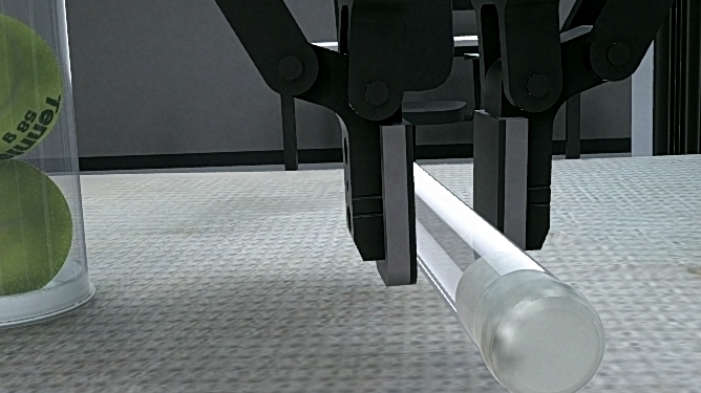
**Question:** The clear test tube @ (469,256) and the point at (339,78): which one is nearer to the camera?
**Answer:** the clear test tube @ (469,256)

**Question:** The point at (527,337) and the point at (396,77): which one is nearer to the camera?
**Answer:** the point at (527,337)

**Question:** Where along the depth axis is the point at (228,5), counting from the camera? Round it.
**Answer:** 19 cm

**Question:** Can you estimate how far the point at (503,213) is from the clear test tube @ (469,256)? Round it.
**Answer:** 4 cm

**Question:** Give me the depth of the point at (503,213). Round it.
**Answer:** 20 cm

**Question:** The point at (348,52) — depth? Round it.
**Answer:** 19 cm

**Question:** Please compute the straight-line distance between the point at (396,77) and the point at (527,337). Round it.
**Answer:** 7 cm

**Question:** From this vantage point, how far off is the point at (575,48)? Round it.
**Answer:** 20 cm

